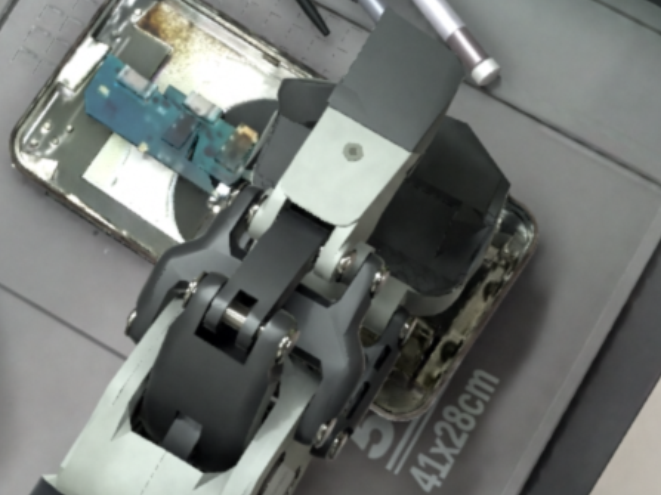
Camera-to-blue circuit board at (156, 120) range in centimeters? 50.5cm
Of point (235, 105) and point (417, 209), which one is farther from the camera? Point (235, 105)
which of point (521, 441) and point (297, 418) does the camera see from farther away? Point (521, 441)
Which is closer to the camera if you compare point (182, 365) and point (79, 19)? Point (182, 365)
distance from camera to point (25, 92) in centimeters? 51.7cm
